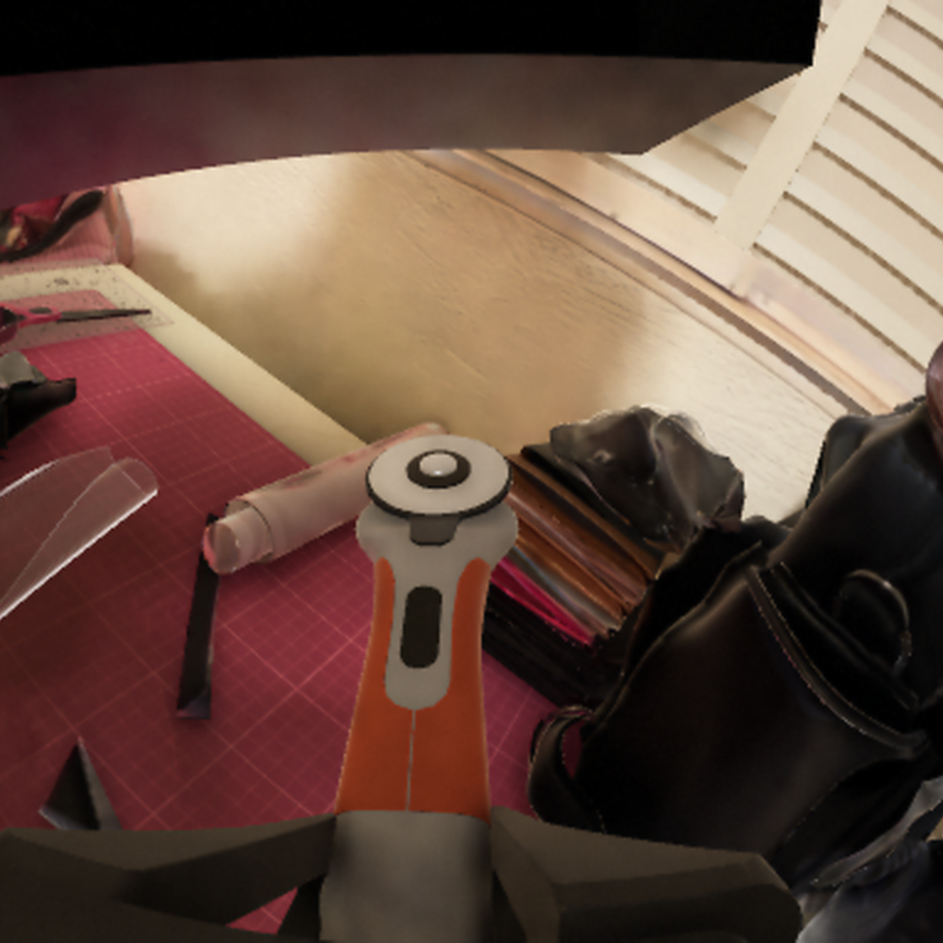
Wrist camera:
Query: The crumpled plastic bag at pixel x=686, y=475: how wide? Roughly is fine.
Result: 9 cm.
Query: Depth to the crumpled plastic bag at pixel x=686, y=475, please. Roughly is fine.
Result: 31 cm.
